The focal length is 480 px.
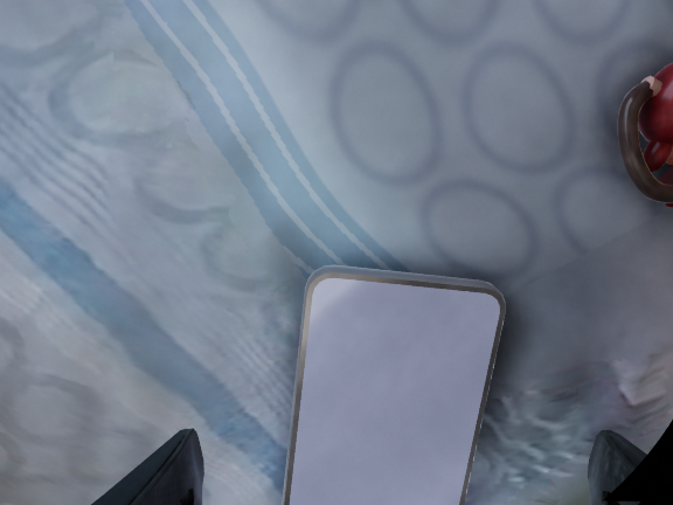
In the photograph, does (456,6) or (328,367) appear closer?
(456,6)

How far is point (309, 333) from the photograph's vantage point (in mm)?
175

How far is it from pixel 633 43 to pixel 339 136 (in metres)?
0.11

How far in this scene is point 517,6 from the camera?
15.4 cm

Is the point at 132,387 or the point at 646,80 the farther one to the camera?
the point at 132,387

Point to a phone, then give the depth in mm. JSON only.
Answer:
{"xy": [387, 374], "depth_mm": 180}

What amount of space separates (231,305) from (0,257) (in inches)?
2.98

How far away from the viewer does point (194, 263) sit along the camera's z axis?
0.565 ft

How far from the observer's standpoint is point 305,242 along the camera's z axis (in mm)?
182

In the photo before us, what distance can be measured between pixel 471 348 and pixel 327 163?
0.09 m

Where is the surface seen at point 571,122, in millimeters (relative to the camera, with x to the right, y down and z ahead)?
(84, -47, 166)

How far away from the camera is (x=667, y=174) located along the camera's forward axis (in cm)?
16.7

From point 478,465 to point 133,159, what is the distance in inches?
7.29

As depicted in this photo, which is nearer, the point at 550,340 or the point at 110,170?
the point at 110,170

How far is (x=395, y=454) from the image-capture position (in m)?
0.19

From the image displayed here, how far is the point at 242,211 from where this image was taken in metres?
0.17

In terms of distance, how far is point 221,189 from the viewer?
6.76 inches

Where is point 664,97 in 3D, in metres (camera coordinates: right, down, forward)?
(0.105, -0.049, 0.145)
